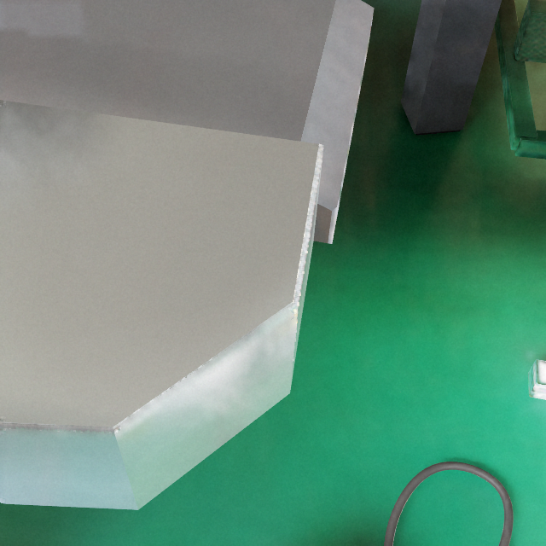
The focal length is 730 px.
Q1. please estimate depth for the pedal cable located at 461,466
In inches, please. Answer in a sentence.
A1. That's 46.1 in.

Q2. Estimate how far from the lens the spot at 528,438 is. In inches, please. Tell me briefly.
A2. 48.0 in or so.

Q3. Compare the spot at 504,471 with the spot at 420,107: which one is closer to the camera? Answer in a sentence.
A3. The spot at 504,471 is closest.

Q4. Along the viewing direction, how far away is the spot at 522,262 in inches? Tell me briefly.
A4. Roughly 57.6 in.

